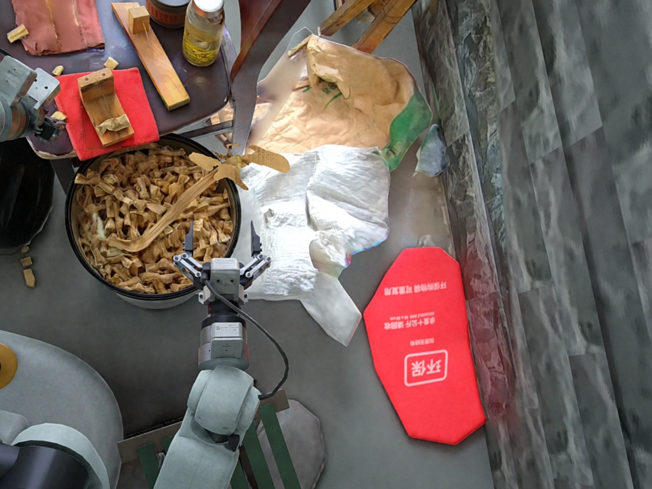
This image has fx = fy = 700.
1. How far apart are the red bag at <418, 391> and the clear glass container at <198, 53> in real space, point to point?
3.2 feet
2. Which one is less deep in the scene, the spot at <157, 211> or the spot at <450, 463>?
The spot at <157, 211>
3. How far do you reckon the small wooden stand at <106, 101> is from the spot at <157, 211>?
0.7 feet
